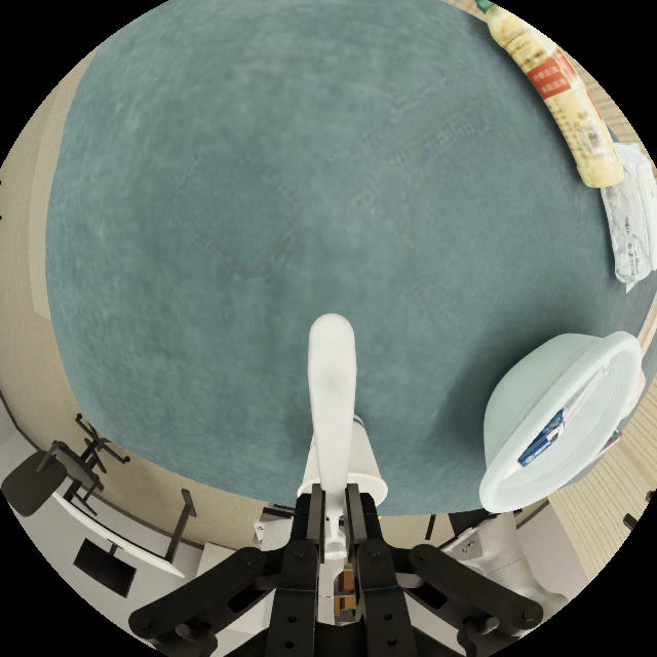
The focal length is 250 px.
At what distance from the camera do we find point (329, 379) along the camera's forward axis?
0.078 m

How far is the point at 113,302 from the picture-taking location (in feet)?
0.657

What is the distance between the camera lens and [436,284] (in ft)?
0.642

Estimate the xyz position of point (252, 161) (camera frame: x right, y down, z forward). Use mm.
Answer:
(-59, -128, 158)

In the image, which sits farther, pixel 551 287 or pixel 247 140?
pixel 551 287

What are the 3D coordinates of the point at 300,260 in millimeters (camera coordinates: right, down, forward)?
(-22, -53, 189)

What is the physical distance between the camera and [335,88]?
5.24 inches

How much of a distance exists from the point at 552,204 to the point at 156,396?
19.18 inches

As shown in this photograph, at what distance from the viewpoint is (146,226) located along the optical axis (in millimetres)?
173

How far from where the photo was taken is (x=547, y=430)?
0.197 meters

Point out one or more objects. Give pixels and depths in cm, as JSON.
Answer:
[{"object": "white brush", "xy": [339, 374], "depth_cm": 7.7}]

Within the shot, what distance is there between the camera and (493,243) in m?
0.180

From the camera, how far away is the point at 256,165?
0.523 ft

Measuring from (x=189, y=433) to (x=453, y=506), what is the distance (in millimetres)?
468

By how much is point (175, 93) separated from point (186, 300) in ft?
0.660

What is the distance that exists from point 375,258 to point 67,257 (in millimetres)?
354

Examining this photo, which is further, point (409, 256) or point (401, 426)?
point (401, 426)

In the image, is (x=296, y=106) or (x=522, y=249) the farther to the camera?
(x=522, y=249)
